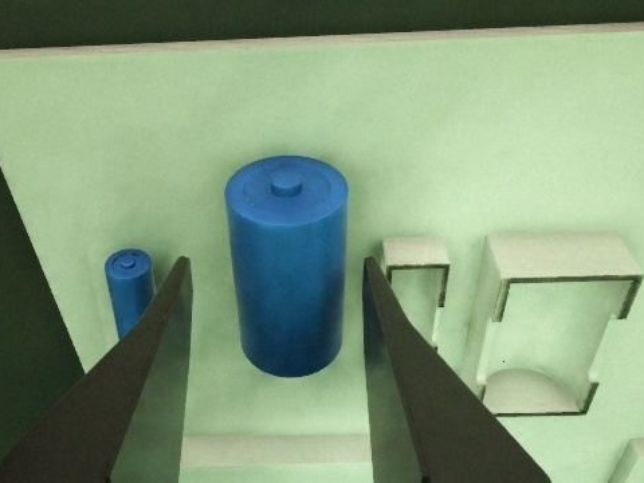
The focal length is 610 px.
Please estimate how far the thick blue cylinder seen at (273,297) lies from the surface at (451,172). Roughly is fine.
The distance is about 6 centimeters.
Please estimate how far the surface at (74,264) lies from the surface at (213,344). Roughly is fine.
The distance is about 6 centimeters.
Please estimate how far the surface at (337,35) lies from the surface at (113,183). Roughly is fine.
The distance is about 8 centimeters.
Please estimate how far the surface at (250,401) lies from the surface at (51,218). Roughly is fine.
The distance is about 11 centimeters.
